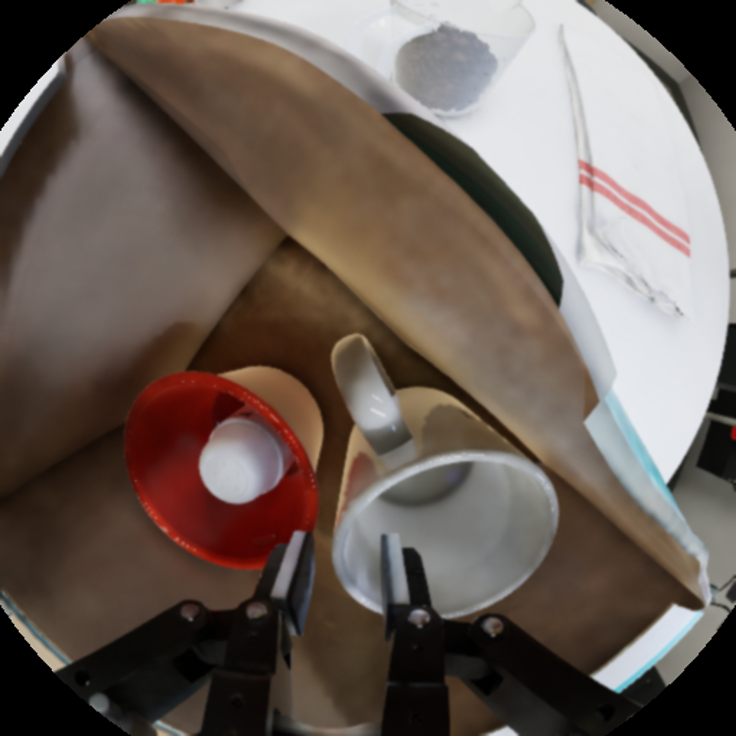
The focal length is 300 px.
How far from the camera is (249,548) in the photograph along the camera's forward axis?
11.3 cm

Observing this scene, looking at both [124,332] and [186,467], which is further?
[186,467]

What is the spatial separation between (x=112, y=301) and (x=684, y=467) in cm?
194.0

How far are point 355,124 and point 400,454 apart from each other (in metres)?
0.085

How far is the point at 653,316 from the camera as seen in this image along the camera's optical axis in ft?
0.559

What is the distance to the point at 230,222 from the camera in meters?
0.107

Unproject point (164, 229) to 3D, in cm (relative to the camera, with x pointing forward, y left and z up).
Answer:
(7.6, 6.7, 4.5)

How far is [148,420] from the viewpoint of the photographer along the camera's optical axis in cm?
10.5

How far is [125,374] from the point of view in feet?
0.357

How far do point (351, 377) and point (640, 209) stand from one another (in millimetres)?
271

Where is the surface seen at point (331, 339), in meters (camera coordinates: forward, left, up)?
(0.172, 0.021, 0.016)

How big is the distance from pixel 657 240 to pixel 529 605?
0.284 m

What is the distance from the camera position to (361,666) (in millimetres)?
106

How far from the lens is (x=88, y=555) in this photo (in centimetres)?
6.6

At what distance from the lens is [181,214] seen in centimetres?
7.8

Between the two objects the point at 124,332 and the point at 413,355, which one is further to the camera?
the point at 413,355

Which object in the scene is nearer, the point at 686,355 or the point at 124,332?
the point at 124,332
